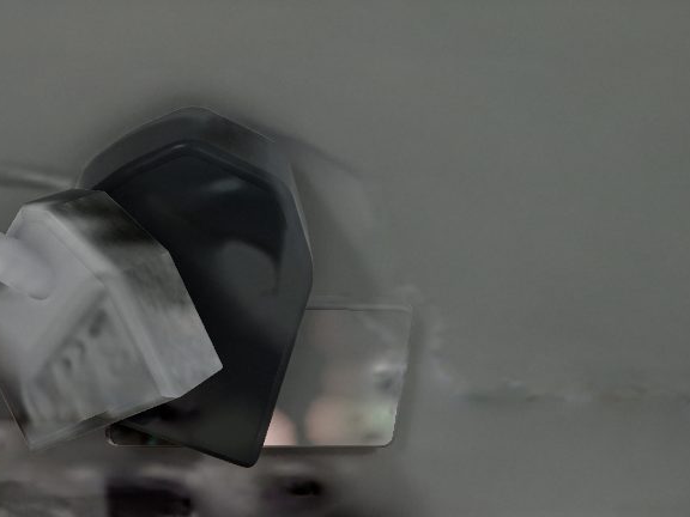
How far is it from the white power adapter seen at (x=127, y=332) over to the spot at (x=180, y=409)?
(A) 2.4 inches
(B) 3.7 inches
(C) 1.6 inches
A
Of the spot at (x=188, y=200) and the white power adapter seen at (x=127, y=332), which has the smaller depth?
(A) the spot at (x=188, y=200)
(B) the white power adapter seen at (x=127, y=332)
B
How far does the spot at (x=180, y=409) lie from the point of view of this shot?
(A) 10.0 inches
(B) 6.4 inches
A
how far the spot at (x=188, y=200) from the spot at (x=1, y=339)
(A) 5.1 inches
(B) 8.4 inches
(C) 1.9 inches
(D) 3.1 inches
C
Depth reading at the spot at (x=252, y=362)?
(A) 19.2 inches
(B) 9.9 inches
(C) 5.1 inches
B
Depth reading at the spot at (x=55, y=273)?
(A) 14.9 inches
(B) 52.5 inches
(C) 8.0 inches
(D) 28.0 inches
C
